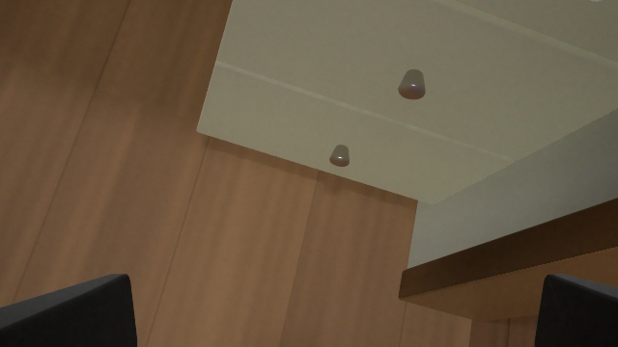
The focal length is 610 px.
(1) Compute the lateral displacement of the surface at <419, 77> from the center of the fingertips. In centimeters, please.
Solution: 8.9 cm right
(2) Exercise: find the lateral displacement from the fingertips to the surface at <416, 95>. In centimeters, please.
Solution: 8.7 cm right
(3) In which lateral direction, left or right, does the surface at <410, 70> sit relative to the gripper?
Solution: right
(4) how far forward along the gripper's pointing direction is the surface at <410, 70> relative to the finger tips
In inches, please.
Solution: 17.0 in
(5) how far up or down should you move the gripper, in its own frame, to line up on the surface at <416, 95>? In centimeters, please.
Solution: 6.4 cm down
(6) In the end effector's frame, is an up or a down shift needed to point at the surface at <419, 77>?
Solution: down
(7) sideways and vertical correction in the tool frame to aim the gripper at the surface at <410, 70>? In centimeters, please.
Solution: 8.2 cm right, then 4.4 cm down
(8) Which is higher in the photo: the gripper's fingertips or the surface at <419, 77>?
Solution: the surface at <419, 77>
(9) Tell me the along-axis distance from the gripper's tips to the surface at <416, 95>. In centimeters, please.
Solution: 42.5 cm
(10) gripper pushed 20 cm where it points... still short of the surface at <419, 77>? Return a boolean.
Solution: true
